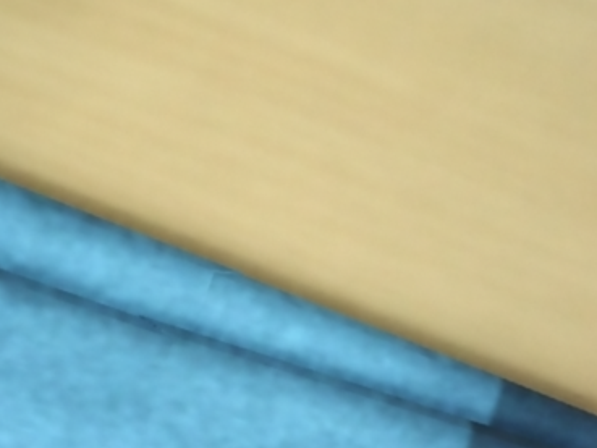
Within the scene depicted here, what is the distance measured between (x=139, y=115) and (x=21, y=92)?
2.0 cm

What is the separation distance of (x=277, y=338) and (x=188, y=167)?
3.2 cm

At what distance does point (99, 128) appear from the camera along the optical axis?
0.632 feet

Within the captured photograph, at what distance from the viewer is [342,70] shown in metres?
0.199

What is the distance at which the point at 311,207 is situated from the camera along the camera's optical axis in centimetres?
20.2

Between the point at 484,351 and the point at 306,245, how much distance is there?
0.038m

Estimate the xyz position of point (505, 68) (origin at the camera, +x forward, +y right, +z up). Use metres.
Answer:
(0.204, 0.036, 0.027)

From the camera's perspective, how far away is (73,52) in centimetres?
19.0

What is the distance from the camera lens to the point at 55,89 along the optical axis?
0.190 metres

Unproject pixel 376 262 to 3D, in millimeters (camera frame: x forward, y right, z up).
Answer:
(205, 13, -7)

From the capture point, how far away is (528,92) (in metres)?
0.205

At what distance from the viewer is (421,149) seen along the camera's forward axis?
8.01 inches

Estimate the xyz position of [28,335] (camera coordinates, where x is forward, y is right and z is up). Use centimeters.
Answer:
(18.7, -4.3, -1.8)

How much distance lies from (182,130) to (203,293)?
1.07 inches

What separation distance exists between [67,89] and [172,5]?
0.072ft

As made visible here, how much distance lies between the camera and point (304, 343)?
200mm

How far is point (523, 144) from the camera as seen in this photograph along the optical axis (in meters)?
0.207

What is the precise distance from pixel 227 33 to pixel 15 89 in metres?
0.036
